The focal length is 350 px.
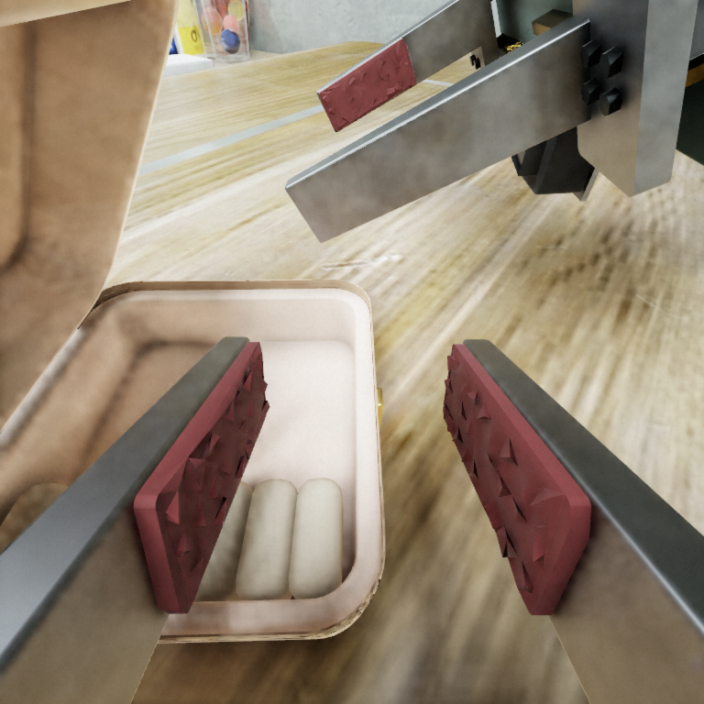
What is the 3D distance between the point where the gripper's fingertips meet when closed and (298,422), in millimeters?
51

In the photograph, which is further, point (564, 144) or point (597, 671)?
point (564, 144)

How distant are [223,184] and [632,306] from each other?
24.8 centimetres

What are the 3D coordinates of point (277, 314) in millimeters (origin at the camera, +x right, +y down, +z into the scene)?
(-27, -14, 128)

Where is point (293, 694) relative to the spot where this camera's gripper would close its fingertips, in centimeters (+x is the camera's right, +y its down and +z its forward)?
(-1.3, 6.6, 0.2)

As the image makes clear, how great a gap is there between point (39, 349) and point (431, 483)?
0.378 ft

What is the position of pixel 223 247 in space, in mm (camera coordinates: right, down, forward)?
(-69, -56, 187)

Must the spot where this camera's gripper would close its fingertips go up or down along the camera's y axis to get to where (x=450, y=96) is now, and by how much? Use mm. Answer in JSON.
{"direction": "up", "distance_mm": 59}

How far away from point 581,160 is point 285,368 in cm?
12.7

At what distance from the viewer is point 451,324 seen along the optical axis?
0.485 ft

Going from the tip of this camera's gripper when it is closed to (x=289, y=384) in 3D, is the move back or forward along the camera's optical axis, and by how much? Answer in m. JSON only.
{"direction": "forward", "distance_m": 0.054}

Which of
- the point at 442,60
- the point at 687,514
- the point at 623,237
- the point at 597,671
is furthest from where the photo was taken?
the point at 623,237

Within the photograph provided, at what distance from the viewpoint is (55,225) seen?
100mm

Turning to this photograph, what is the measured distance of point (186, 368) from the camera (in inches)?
5.10

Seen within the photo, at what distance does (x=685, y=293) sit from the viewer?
16.2cm

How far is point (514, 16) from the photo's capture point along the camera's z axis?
0.447 feet

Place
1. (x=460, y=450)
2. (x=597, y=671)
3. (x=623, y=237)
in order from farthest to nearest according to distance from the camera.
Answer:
(x=623, y=237) → (x=460, y=450) → (x=597, y=671)

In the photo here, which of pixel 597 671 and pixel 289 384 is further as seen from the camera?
pixel 289 384

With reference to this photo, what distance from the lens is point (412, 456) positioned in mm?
108

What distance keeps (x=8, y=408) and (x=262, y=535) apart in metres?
0.069

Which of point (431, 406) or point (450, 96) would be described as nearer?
point (450, 96)

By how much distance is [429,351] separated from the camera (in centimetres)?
13.7

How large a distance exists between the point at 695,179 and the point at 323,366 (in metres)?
0.311

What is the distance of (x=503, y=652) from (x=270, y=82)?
1.833ft

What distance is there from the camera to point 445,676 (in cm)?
7.5

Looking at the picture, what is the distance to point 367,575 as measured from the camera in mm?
67

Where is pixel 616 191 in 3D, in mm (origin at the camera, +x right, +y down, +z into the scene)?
(179, -109, 235)
